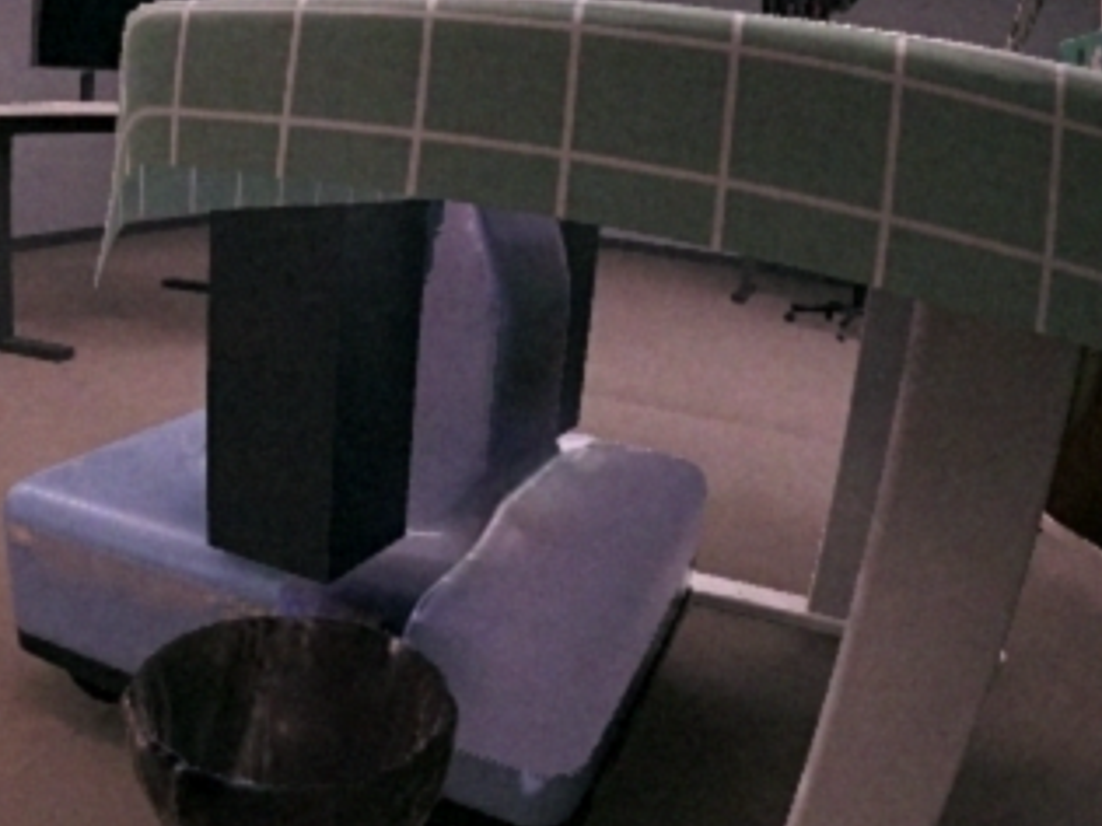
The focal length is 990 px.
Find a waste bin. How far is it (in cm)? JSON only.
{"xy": [341, 747], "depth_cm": 87.0}
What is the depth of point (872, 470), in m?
1.366
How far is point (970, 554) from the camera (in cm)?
42.0
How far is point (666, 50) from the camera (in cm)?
25.6
